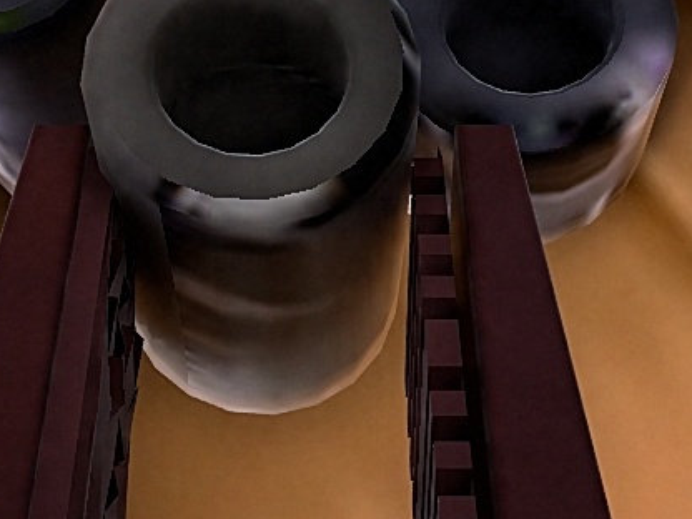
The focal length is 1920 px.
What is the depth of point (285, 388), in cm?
14.3
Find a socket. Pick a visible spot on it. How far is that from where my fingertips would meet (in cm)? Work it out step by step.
Where the fingertips would meet: pixel (274, 258), depth ~ 13.5 cm
Socket: pixel (268, 285), depth ~ 12.6 cm
Ahead = object depth - fingertip depth = 12.6 - 13.5 = -0.9 cm
Right of the fingertips ~ 0.0 cm
Down from the fingertips ~ 0.1 cm
Straight-line distance = sqrt(ahead**2 + right**2 + down**2) = sqrt((-0.9)**2 + 0.0**2 + 0.1**2) = 0.9 cm
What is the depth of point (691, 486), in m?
0.168
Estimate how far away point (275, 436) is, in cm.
16.8
